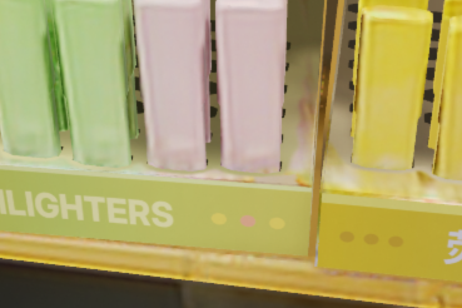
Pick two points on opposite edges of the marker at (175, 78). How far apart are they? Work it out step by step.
True span ≈ 2.2 cm
Opposite edges: (139, 79), (206, 78)
Span in pixels = √((206 - 139)² + (79 - 78)²) = 67 px
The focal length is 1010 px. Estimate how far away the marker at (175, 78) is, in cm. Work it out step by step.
Distance from the camera = focal length × true span / span in pixels = 1010 × 2.2 / 67 = 33.2 cm
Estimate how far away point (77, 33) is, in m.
0.32
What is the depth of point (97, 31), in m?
0.32
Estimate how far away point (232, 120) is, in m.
0.33
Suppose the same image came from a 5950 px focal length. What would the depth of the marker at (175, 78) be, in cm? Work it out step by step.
Distance from the camera = focal length × true span / span in pixels = 5950 × 2.2 / 67 = 195.4 cm
